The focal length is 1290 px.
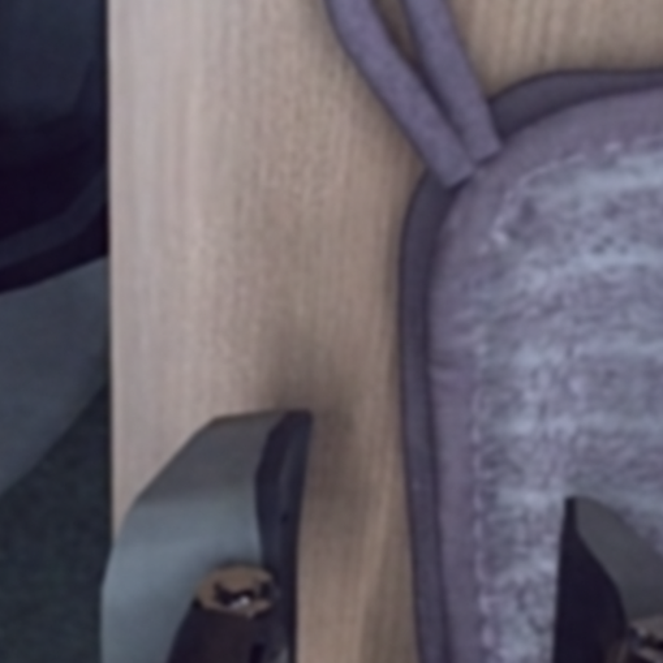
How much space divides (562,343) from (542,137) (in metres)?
0.03

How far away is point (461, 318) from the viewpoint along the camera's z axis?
18.9 cm

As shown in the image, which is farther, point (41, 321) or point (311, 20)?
point (41, 321)

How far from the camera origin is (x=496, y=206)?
0.18m

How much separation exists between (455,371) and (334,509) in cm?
3.7

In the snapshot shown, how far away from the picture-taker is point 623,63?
0.605 ft

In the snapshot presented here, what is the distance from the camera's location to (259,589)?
13.5 cm

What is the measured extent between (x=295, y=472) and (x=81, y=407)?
44.4 cm

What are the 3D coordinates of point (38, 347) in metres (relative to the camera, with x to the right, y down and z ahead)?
(-0.122, 0.007, 0.538)

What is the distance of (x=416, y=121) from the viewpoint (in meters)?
0.17

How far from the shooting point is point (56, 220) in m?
0.53

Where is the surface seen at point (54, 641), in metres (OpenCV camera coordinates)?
(-0.223, 0.249, 1.025)

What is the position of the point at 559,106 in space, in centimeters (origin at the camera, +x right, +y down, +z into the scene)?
(3.2, -3.1, 18.1)

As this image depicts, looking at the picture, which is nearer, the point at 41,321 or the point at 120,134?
the point at 120,134

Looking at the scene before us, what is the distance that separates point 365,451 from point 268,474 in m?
0.06

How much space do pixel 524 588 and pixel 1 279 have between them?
1.673 feet

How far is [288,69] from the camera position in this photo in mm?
185

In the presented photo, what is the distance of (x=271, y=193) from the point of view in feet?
0.63

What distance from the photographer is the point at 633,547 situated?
16.7 cm

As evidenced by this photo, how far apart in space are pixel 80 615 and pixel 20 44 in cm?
55.9

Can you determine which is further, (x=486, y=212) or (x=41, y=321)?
(x=41, y=321)
